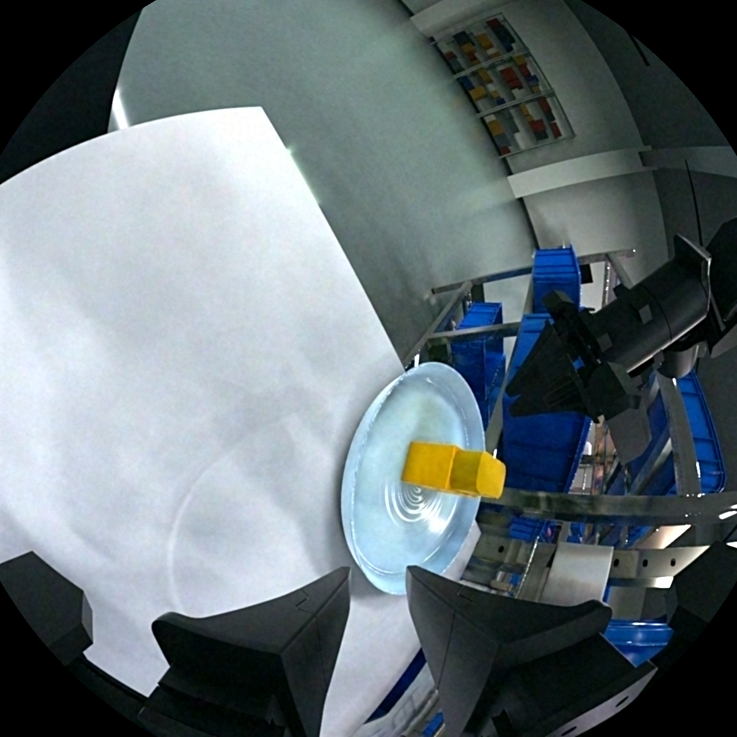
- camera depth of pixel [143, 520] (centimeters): 8.8
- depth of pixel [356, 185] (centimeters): 131.9
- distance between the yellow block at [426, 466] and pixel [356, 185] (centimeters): 152.3
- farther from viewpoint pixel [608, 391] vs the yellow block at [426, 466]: yellow block at [426, 466]
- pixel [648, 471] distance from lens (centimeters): 42.9
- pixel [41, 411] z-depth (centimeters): 6.2
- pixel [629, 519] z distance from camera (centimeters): 28.4
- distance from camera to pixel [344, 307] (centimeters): 18.4
